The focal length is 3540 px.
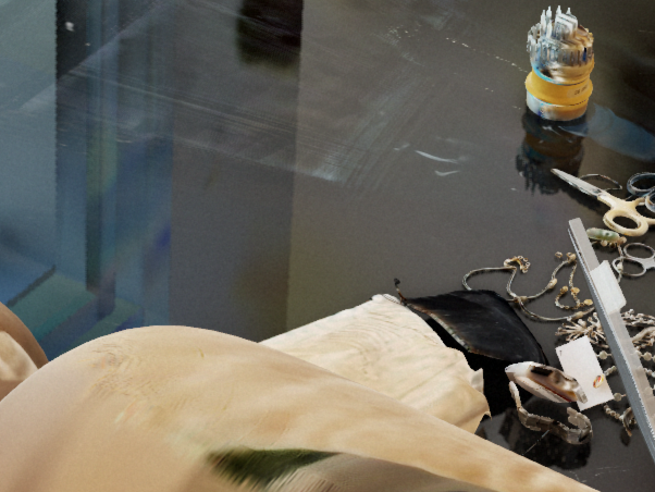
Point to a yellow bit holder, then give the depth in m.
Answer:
(556, 54), 2.891 m

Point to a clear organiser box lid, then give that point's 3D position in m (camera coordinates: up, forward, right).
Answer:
(617, 340), at (-0.062, 2.330, 0.191)

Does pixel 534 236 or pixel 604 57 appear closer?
pixel 534 236

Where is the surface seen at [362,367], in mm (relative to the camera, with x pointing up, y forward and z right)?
(-89, 2585, 26)

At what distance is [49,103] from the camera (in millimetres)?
2910

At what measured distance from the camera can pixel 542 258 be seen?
276.8cm

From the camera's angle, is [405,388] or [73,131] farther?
[73,131]

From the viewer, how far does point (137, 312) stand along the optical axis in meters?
2.684

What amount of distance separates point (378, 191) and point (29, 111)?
30.0 centimetres

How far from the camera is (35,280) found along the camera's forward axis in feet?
8.897

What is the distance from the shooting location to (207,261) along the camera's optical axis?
2.742 meters

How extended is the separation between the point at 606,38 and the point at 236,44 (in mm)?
318

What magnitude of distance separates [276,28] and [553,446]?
1.940 ft

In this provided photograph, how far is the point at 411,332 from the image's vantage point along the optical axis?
261.0 cm

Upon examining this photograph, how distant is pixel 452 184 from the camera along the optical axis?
2.844 metres

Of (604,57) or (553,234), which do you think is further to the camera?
(604,57)

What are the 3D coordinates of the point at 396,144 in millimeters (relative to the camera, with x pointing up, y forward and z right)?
(83, 2887, 56)

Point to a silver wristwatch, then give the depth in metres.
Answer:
[571,390], 2.581 metres

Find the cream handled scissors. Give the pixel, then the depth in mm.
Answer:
(626,210), 2811 mm

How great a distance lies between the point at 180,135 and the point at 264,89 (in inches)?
3.93

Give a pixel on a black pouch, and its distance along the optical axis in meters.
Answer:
[497, 331], 2.637 meters

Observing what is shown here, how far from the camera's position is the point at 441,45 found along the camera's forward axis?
3013 mm

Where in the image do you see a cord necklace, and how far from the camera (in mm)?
(552, 282), 2734 mm
